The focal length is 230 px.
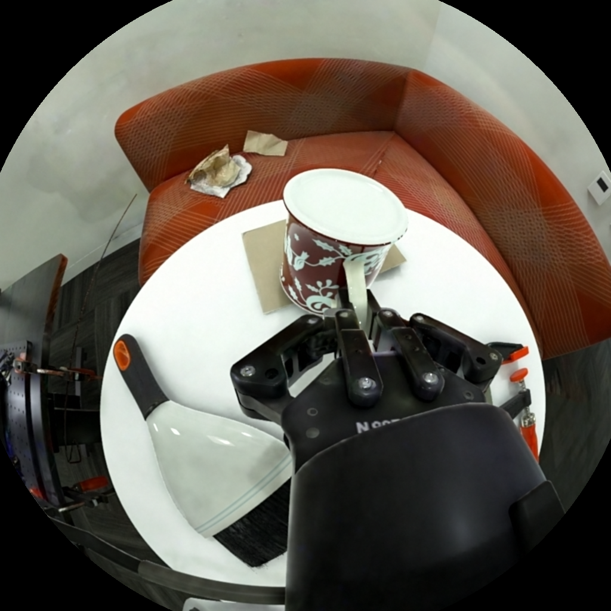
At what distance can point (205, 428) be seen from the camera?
161mm

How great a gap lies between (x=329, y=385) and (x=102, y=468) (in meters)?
1.533

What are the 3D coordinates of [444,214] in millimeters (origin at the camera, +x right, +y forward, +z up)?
(460, 621, 301)

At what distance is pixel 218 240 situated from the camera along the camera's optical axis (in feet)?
0.847

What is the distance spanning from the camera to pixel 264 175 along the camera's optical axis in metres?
0.670

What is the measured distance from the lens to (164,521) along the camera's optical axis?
0.143 metres

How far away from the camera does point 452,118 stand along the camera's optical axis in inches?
20.07

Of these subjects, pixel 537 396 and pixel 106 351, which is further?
pixel 106 351

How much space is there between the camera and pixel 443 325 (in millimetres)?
111

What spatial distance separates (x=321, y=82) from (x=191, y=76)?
20.87 inches

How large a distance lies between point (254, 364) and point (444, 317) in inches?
8.65

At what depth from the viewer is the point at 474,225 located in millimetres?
612

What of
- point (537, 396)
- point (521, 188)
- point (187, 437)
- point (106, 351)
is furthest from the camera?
point (106, 351)

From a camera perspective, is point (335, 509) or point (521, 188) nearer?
point (335, 509)

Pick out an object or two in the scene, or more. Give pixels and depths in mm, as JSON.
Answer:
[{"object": "red floral mug", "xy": [364, 218], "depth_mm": 140}, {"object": "crumpled paper", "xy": [227, 172], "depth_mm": 657}]

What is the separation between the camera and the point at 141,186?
87.7cm

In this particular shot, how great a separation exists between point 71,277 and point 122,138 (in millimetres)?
1291

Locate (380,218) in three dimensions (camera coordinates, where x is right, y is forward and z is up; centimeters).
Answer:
(5.1, 14.2, 5.9)
